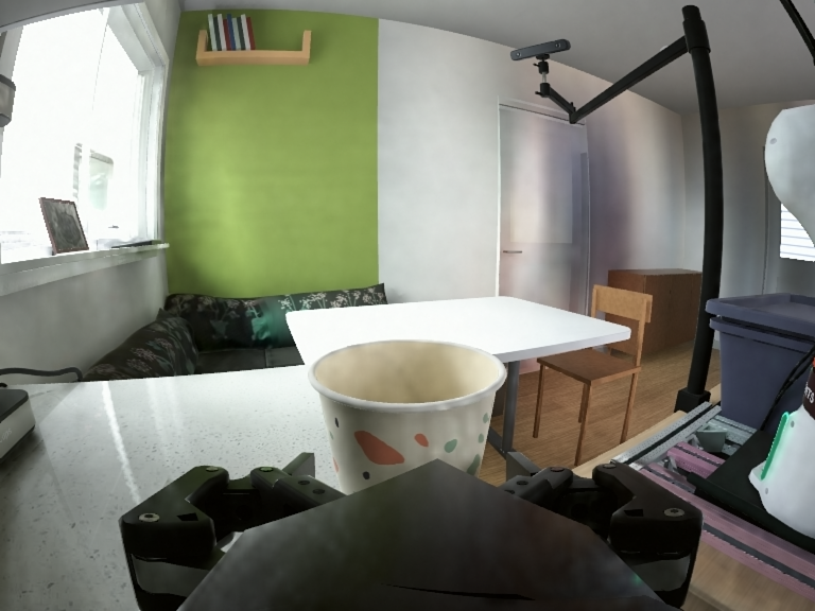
**Question:** The spot at pixel (x=98, y=461) or the spot at pixel (x=808, y=506) — which is the hand nearer to?
**Answer:** The spot at pixel (x=98, y=461).

**Question:** To line the hand up with the spot at pixel (x=782, y=159), how far left or right, and how far up or down?
**Answer:** 12.2 inches right, then 7.9 inches up.

